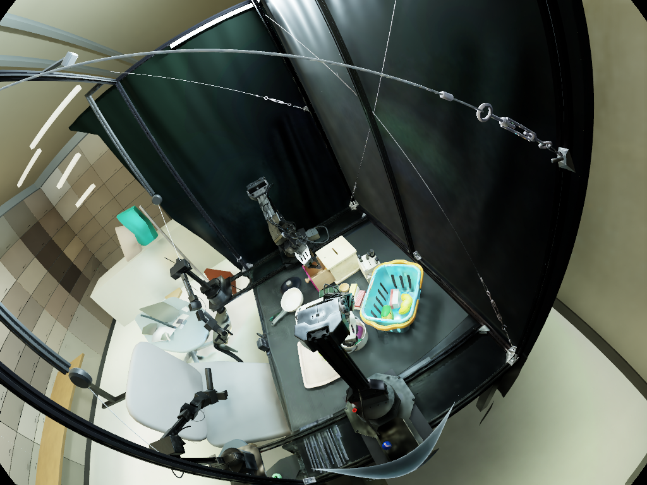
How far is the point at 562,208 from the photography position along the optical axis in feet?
0.93

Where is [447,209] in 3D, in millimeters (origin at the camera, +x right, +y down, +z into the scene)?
(338, -89, 679)

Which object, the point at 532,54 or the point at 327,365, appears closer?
the point at 532,54

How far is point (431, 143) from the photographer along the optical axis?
1.894ft

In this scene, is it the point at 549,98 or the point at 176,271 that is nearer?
the point at 549,98

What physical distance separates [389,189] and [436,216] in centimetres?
28.3

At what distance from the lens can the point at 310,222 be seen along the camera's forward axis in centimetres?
158.3

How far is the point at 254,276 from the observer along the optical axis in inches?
59.20

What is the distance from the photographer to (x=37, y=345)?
243 mm

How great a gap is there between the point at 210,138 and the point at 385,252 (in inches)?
39.15

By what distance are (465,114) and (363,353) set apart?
0.80m

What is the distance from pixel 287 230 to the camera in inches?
54.33

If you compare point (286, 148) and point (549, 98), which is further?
point (286, 148)

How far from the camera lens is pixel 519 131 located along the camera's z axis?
12.61 inches

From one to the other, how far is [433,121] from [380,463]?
0.88m

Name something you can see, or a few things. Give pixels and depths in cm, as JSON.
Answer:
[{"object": "white pan", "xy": [292, 297], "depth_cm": 123.5}, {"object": "blue basket", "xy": [397, 269], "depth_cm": 97.5}]

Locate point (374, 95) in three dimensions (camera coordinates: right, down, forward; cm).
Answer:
(14.3, -41.3, 67.3)

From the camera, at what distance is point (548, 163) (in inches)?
11.74
